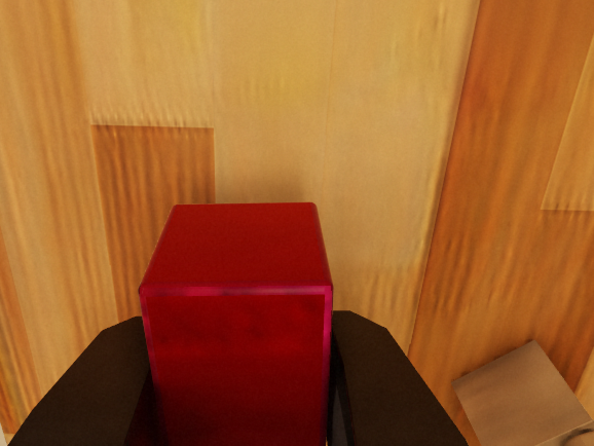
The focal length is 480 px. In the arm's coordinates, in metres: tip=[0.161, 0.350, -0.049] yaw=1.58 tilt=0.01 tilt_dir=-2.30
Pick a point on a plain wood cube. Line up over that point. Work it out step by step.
Plain wood cube: at (537, 392)
Where the gripper would land: (252, 253)
Gap right in the picture ≈ 0.081 m
Gap up in the picture ≈ -0.036 m
Picture right, in the arm's axes = (cos(yaw), sin(yaw)) = (cos(1.58), sin(1.58)) = (-0.009, 1.000)
Picture up, in the arm's axes = (-sin(yaw), cos(yaw)) = (-1.000, -0.009)
Move = gap right · picture right + gap up · picture up = 0.081 · (-0.009, 1.000) + (-0.036) · (-1.000, -0.009) = (0.035, 0.081) m
Target = tip + move = (0.161, 0.350) + (0.035, 0.081) = (0.196, 0.431) m
Length of the move = √(0.035² + 0.081²) = 0.088 m
Lined up to begin with (within 0.02 m)? 0.088 ≥ 0.02, so no
